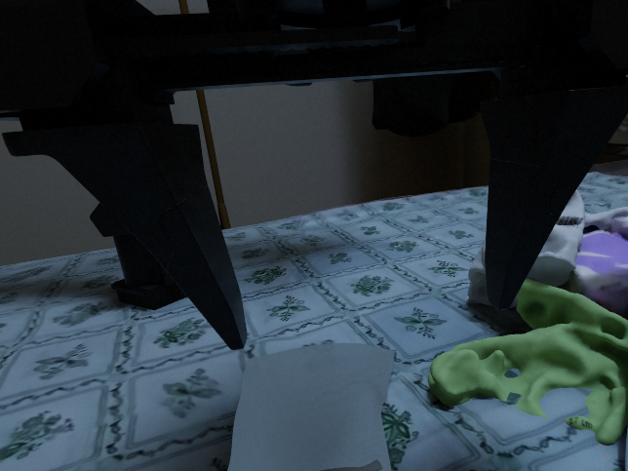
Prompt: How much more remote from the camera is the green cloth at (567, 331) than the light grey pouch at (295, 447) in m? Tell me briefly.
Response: 0.039 m behind.

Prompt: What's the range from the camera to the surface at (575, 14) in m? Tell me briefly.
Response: Somewhere near 0.121 m.

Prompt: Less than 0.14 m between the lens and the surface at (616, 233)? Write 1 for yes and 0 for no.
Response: 0

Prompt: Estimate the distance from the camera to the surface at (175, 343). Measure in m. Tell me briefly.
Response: Looks like 0.373 m.

